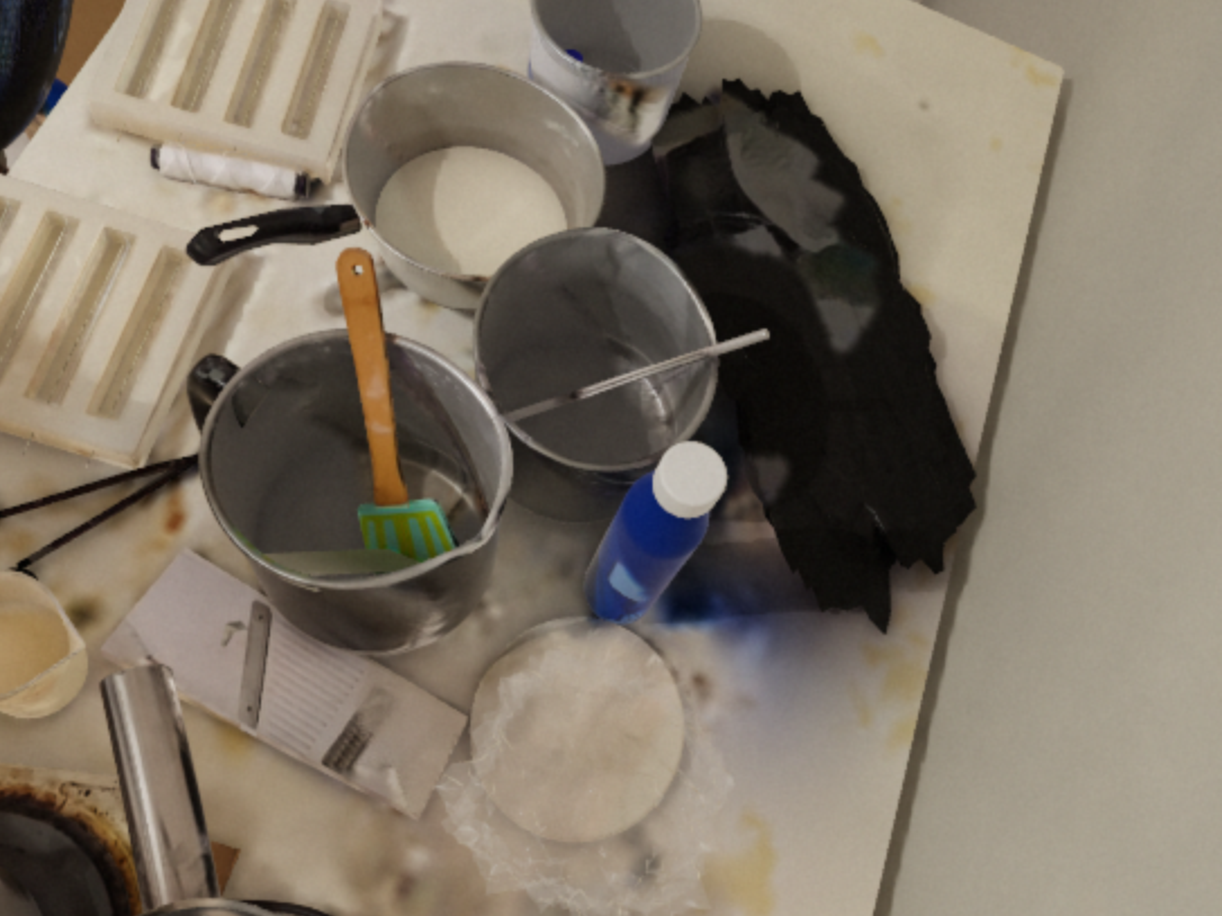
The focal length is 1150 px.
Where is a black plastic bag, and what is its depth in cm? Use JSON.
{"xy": [820, 426], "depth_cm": 89.5}
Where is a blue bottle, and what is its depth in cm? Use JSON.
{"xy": [676, 491], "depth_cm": 61.7}
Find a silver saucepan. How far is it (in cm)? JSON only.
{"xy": [439, 196], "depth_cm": 90.3}
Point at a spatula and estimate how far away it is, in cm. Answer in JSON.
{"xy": [363, 311], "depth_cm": 69.3}
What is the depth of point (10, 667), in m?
0.683
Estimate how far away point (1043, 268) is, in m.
1.019
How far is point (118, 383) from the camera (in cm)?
79.5
